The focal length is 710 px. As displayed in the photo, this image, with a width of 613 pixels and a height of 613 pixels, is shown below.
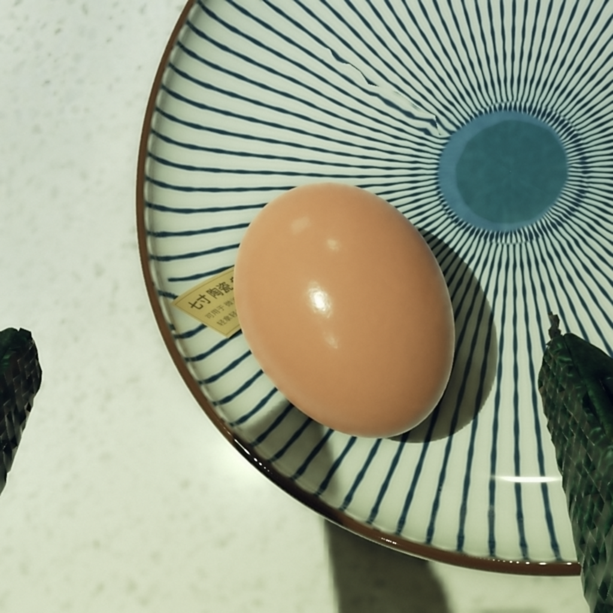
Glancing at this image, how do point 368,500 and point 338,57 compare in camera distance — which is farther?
point 338,57

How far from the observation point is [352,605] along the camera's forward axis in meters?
0.174

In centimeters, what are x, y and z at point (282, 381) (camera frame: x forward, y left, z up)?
(14.0, 0.5, -1.5)

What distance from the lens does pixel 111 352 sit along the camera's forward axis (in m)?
0.203

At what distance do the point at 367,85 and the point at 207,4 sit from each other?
0.046m

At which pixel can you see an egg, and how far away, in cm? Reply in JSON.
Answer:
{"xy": [307, 271], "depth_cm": 13.3}

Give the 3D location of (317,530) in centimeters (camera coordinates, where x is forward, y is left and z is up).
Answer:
(18.0, -0.3, -5.6)

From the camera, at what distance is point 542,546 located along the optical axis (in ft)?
0.463

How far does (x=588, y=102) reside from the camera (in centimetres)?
17.4

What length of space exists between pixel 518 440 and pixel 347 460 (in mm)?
38

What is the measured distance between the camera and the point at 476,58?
18.2 cm

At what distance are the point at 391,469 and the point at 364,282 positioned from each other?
50 millimetres

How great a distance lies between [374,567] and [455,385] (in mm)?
50

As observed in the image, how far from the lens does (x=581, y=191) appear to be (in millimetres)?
170

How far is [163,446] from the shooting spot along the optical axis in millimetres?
194

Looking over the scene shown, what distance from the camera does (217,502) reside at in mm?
187

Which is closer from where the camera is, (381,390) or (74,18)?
(381,390)

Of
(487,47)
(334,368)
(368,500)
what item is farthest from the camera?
(487,47)
